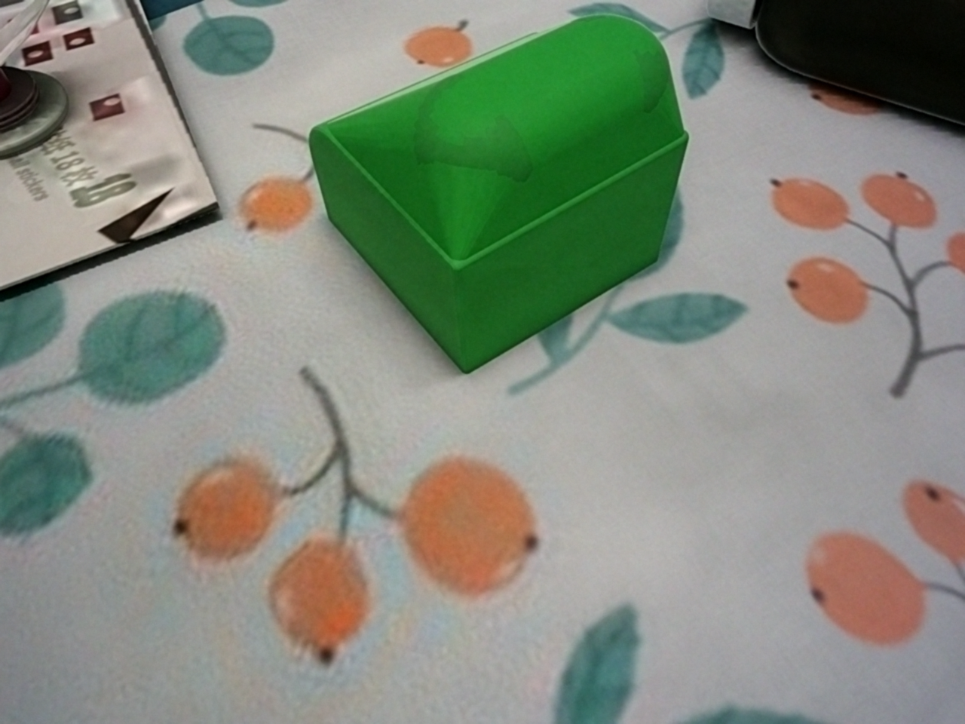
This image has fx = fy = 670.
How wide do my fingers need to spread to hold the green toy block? 3.3 inches
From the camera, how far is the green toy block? 5.0 inches
